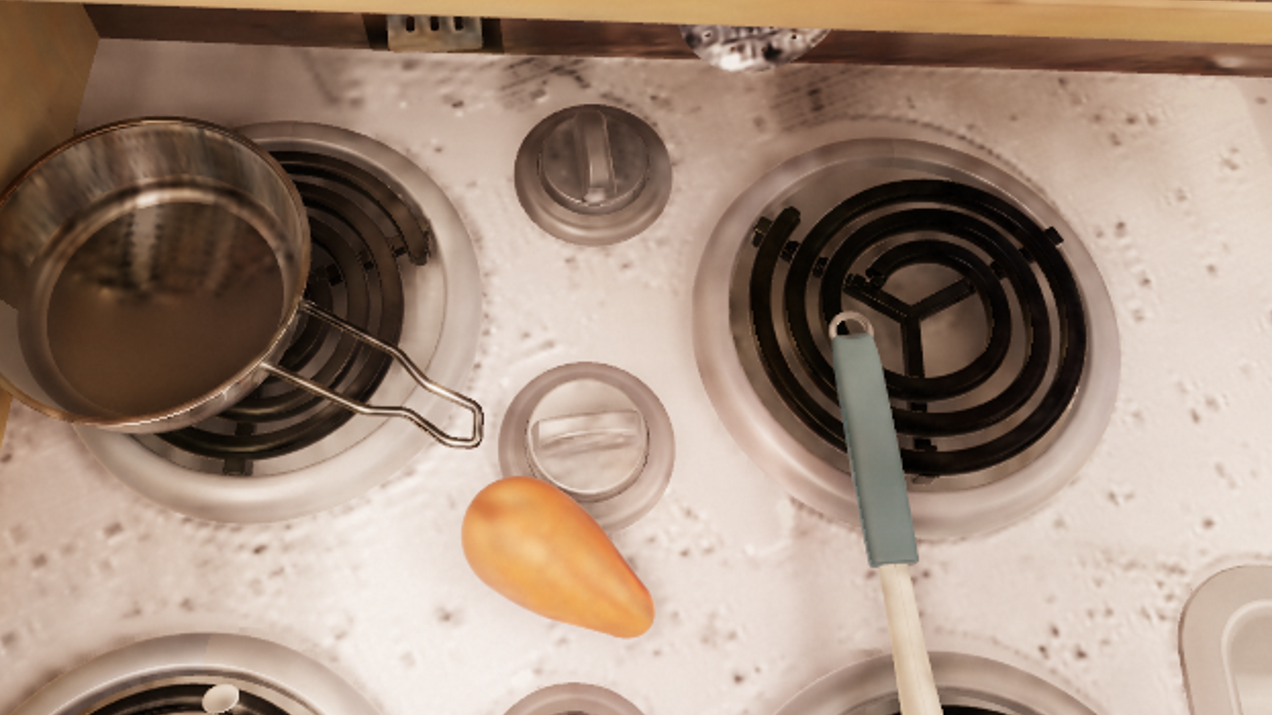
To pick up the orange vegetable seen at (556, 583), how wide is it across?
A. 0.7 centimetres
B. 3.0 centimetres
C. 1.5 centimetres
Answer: B
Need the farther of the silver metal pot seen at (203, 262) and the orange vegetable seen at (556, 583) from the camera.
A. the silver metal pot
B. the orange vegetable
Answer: A
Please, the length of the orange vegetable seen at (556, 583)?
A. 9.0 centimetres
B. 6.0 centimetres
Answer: B
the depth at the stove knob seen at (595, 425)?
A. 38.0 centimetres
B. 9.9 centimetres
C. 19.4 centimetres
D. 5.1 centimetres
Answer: A
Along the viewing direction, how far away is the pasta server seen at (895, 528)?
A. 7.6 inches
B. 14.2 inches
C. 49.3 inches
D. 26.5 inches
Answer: B
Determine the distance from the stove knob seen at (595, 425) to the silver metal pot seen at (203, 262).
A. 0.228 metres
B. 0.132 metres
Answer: B
